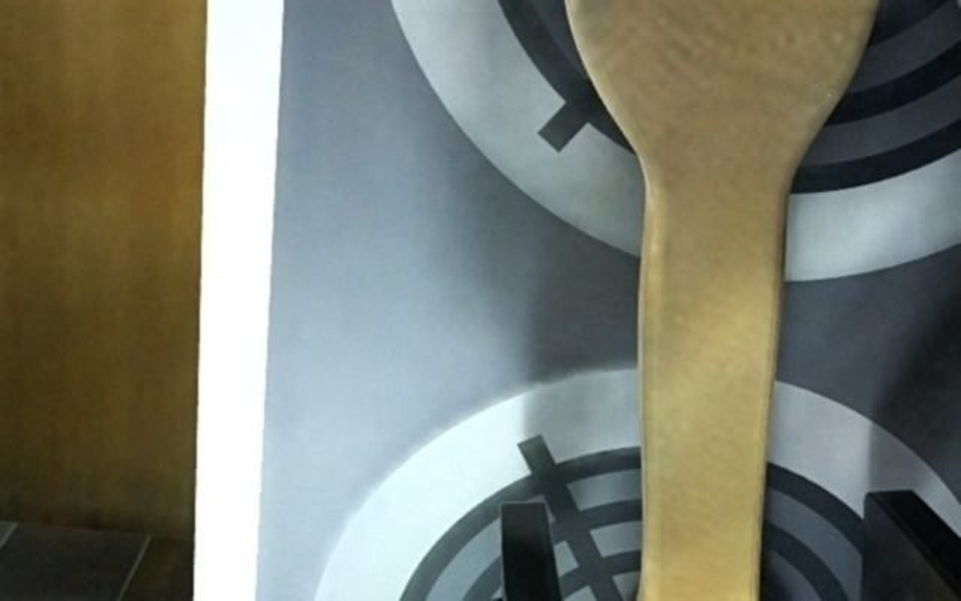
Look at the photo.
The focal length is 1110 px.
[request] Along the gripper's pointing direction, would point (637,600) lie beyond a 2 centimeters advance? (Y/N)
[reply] N
